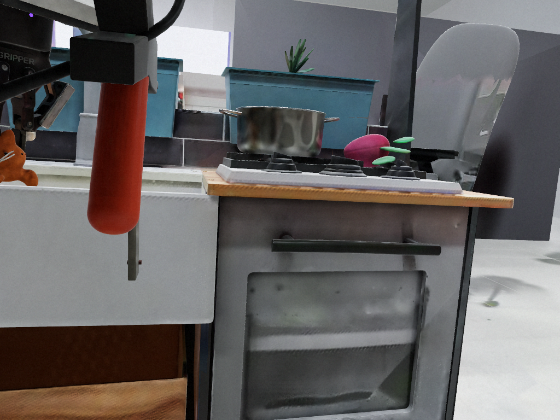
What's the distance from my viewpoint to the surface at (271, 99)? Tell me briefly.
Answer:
I'd say 0.701m.
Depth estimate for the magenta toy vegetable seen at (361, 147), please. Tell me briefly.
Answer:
That's 0.635m.
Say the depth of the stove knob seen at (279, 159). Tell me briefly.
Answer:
That's 0.511m.
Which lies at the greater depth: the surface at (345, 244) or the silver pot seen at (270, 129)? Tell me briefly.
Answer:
That would be the silver pot seen at (270, 129).
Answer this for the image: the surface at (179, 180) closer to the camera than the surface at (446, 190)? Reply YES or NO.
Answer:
NO.
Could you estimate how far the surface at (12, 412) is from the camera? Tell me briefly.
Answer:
I'd say 0.461m.
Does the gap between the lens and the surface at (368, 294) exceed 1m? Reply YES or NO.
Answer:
NO.
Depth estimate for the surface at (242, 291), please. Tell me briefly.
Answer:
I'd say 0.503m.
